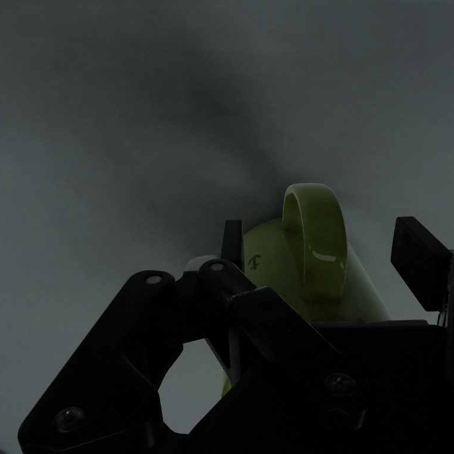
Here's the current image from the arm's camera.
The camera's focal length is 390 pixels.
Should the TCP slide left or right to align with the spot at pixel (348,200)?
right
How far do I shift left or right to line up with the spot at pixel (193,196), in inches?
left 2.4 inches
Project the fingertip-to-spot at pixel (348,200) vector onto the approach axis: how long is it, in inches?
approx. 2.4 inches
